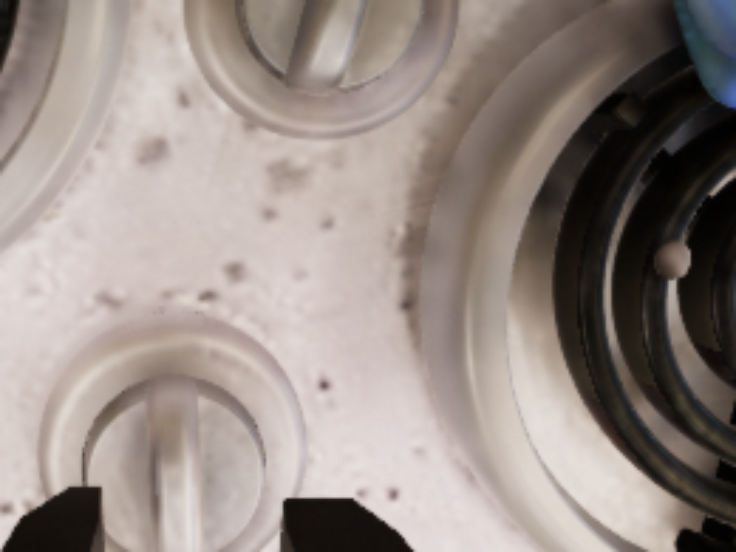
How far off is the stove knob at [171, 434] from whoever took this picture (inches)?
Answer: 3.9 inches
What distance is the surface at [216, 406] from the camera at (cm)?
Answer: 10.8 centimetres
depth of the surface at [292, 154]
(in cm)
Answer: 10.9 centimetres
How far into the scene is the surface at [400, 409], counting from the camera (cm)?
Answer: 13.5 centimetres
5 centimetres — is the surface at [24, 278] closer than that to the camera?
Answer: No
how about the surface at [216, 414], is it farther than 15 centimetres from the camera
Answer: No
